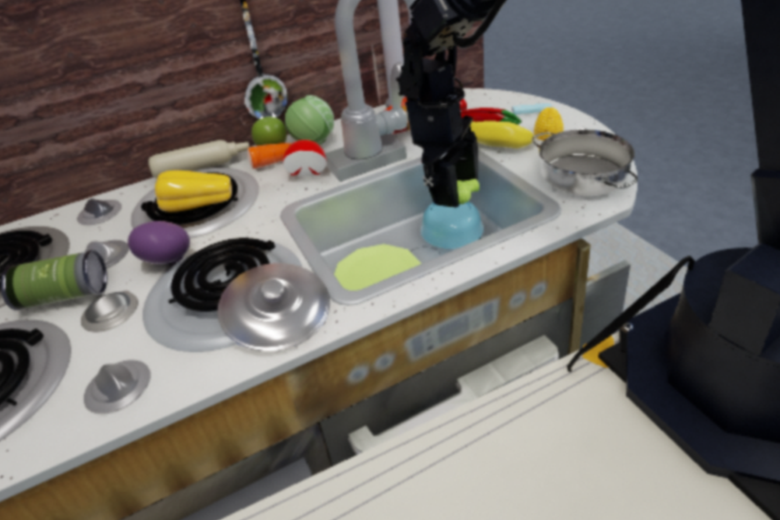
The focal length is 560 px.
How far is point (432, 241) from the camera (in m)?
0.66
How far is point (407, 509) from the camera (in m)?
0.34
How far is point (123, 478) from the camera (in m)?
0.45
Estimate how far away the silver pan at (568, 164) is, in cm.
59.1
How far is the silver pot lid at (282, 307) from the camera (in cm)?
48.9
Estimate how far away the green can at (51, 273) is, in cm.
53.5
